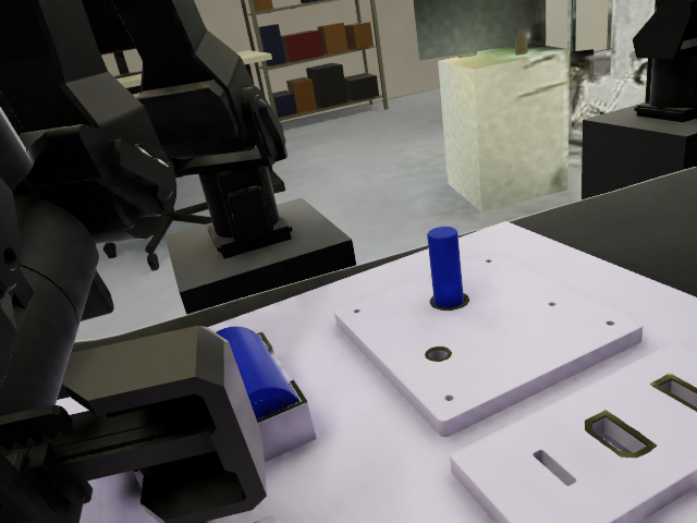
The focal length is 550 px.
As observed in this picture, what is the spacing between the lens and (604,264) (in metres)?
0.326

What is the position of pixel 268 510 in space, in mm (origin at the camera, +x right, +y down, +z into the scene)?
(-29, 92, 204)

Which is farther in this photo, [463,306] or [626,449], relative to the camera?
[463,306]

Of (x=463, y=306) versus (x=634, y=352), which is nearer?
(x=634, y=352)

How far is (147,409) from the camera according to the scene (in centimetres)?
16.0

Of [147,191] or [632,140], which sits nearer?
[147,191]

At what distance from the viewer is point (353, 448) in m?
0.225

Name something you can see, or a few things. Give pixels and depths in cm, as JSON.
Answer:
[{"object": "blue peg", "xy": [438, 254], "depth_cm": 28.2}]

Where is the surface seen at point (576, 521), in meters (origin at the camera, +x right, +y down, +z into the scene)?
(0.070, 0.080, 0.170)

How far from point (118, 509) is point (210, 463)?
6.8cm

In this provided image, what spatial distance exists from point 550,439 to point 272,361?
119 mm

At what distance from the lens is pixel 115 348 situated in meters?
0.144

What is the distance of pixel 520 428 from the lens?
0.208 meters

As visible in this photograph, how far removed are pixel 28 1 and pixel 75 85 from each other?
1.41 inches

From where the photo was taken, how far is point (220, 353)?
144mm

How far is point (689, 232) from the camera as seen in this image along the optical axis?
14.19 inches

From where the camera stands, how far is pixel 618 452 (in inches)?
7.52

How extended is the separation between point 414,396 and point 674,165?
18.80 inches
